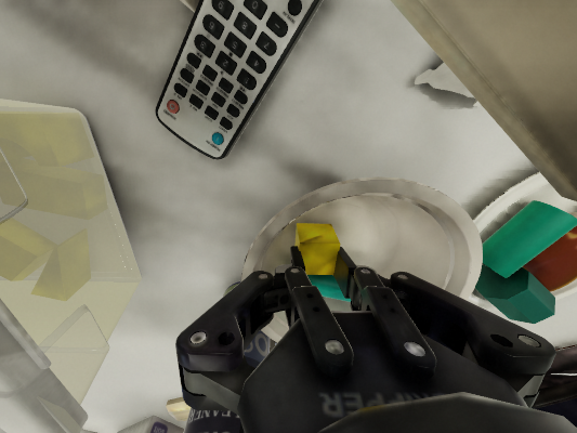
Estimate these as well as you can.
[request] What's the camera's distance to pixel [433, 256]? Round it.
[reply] ~16 cm.
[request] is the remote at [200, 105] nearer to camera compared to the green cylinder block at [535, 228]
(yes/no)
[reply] Yes.
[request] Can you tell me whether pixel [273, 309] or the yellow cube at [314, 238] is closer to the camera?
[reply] Pixel [273, 309].
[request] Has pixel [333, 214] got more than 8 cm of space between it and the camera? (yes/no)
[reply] Yes.
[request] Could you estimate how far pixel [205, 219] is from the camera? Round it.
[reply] ~18 cm.
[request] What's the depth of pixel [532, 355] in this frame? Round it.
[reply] ~8 cm.
